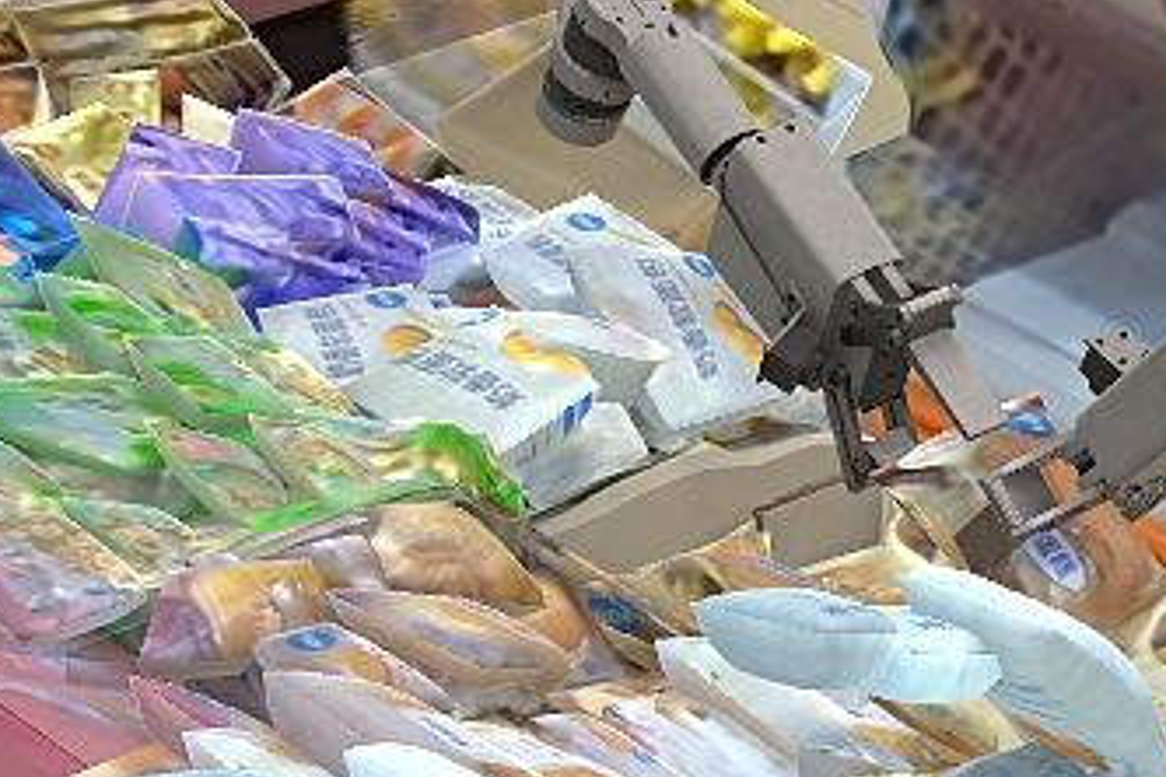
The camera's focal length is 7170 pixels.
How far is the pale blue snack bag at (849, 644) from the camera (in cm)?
317.1
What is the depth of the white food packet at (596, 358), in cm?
371.4
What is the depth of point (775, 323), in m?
3.524
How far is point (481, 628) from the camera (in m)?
3.374
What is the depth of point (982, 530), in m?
3.385
